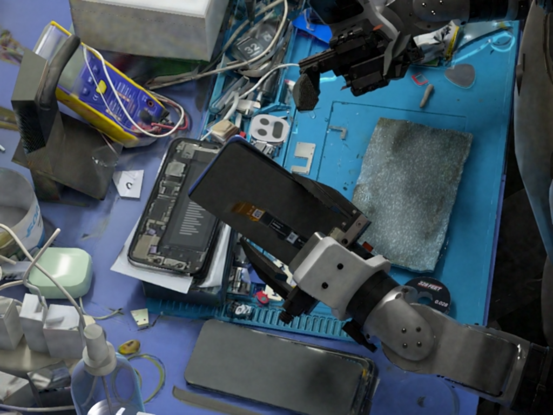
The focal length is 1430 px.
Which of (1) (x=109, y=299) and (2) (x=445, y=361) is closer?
(2) (x=445, y=361)

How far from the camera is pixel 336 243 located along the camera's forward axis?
45.43 inches

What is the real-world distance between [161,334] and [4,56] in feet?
1.328

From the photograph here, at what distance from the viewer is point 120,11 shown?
1.442 m

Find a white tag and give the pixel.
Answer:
(128, 184)

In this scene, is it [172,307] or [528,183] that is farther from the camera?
[172,307]

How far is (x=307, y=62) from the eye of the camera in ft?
4.416

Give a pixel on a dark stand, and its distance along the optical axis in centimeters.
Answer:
[42,148], 138.4 centimeters

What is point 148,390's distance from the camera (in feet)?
4.330

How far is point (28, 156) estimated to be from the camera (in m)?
1.394

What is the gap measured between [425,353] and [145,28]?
48.4 cm

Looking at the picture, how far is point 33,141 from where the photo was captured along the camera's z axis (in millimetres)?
1375

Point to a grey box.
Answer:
[125, 33]

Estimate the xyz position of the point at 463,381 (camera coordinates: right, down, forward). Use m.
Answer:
(0.151, 0.141, 1.158)

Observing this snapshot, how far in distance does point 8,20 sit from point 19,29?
0.020m

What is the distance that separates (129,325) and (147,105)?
247mm

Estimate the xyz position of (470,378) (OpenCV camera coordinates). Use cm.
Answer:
(15.6, 13.8, 115.7)

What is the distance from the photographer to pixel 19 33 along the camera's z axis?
159.0 cm

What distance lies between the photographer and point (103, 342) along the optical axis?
116.6 centimetres

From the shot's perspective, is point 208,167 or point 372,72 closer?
point 208,167
